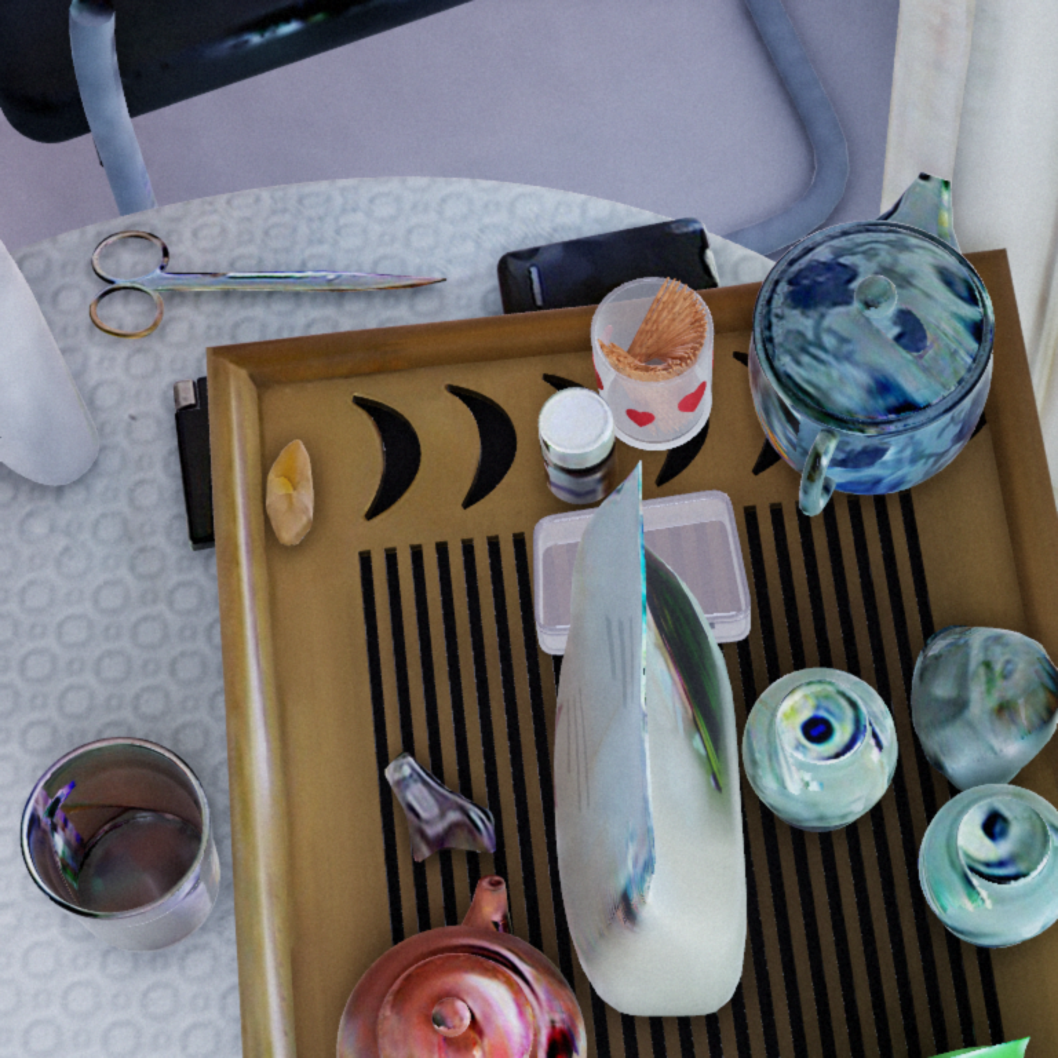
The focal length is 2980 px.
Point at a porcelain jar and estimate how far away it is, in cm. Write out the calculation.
Position in the image: (962, 880)
Edges: (988, 784), (988, 947)
Span in pixels = 947 - 784 = 163 px
Real span ≈ 5.8 cm
Depth = focal length · real span / span in pixels = 2980 · 5.8 / 163 = 106.0 cm
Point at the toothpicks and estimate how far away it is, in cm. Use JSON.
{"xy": [675, 325], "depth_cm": 114.3}
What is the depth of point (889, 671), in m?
1.134
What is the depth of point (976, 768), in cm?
109.2
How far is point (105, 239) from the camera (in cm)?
130.2
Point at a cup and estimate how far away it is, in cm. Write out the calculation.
Position in the image: (112, 867)
Edges: (100, 739), (135, 951)
Span in pixels = √((135 - 100)² + (951 - 739)²) = 215 px
Real span ≈ 8.7 cm
Depth = focal length · real span / span in pixels = 2980 · 8.7 / 215 = 120.6 cm
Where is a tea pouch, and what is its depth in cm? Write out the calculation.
Position in the image: (678, 841)
Edges: (555, 745), (735, 733)
Span in pixels = √((735 - 555)² + (745 - 733)²) = 180 px
Real span ≈ 6.4 cm
Depth = focal length · real span / span in pixels = 2980 · 6.4 / 180 = 106.0 cm
